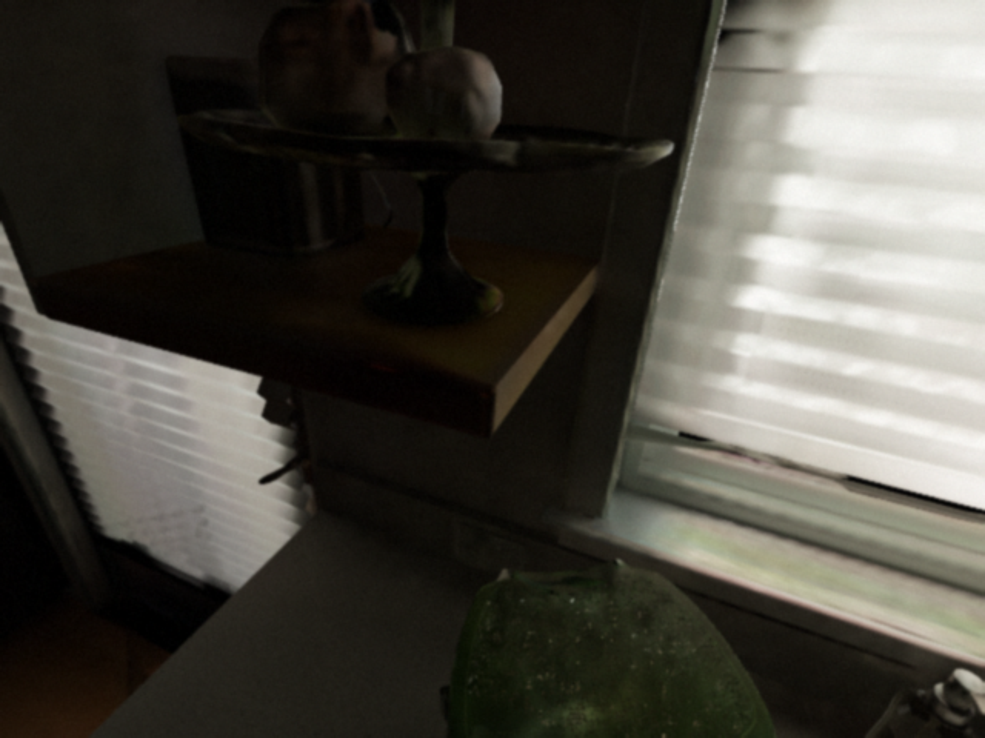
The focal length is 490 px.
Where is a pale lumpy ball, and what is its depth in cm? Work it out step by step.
Pixel: (417, 82)
Opposite edges: (384, 93), (501, 93)
Apparent span = 501 - 384 = 117 px
Actual span ≈ 5.6 cm
Depth = focal length × actual span / apparent span = 490 × 5.6 / 117 = 23.5 cm
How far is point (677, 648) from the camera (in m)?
0.45
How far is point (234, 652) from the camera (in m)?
0.66
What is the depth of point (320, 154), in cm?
21.6
